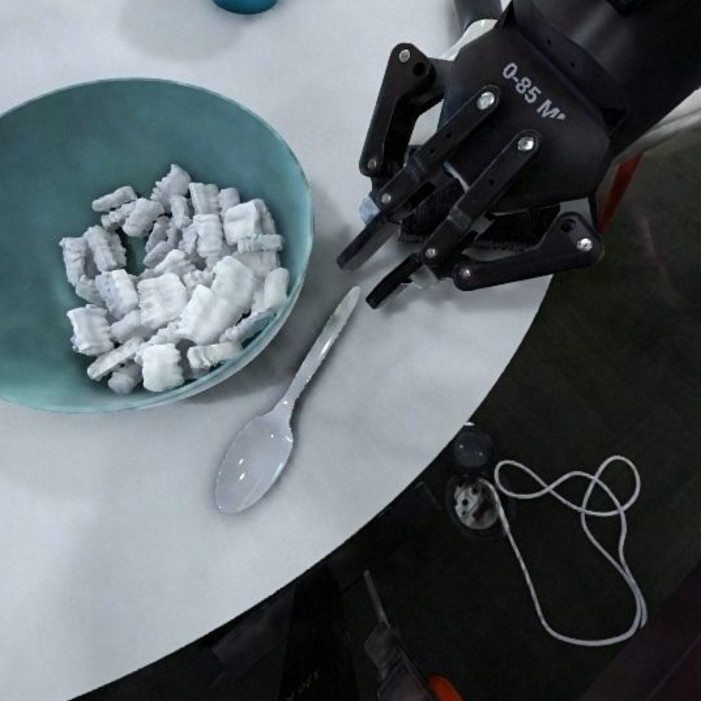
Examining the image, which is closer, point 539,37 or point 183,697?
point 539,37

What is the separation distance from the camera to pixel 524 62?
13.8cm

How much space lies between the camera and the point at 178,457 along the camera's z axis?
0.203 meters

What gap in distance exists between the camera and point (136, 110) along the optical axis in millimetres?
195

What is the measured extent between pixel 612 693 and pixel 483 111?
214 millimetres

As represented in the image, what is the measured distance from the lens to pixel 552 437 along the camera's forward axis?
98.3cm

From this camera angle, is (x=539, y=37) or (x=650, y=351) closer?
(x=539, y=37)

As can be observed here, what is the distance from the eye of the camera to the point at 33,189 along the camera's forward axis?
0.641ft

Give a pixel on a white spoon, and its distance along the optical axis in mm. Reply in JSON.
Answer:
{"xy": [249, 457], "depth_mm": 203}

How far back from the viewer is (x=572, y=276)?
3.666 ft

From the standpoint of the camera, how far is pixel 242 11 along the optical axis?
0.289m

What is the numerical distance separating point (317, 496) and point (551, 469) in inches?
37.60

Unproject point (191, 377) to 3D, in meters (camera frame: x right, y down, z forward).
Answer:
(-0.080, 0.012, 0.189)

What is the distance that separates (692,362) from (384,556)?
1.050 metres

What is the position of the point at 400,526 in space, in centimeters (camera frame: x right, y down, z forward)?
(11.4, 38.3, 84.6)

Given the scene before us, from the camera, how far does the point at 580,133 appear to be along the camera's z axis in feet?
0.442

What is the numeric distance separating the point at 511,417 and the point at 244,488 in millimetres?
935
